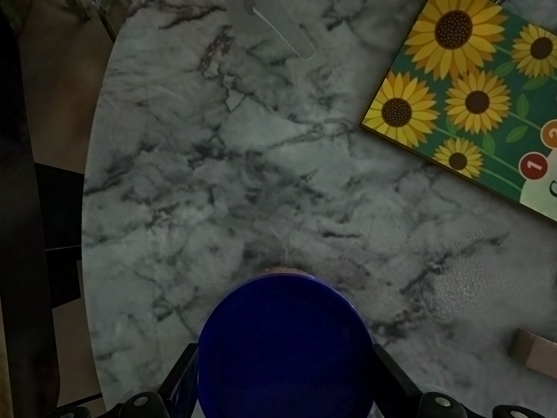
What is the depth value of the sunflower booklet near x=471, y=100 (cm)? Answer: 21.2 cm
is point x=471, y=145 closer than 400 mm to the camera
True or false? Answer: true
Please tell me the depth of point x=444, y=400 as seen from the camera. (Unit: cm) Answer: 7.9 cm
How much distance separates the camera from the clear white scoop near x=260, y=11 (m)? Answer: 0.192 m
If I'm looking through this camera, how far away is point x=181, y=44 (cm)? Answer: 22.3 cm
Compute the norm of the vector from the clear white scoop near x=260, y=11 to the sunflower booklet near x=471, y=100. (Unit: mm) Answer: 187 mm
